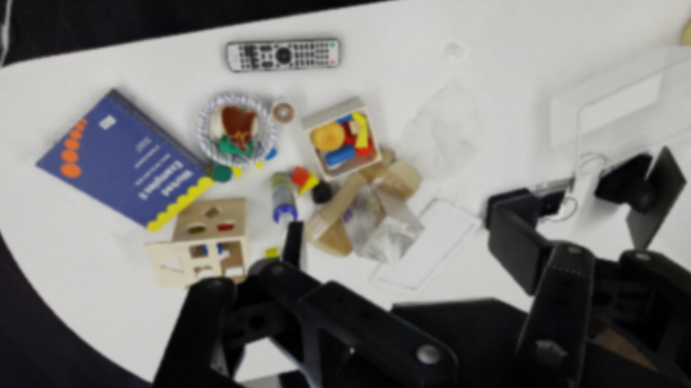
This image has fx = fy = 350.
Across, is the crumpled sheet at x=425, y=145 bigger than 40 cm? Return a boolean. false
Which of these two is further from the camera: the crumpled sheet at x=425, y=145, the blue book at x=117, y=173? the crumpled sheet
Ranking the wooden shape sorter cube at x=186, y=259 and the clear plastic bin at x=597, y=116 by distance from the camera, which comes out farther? the clear plastic bin
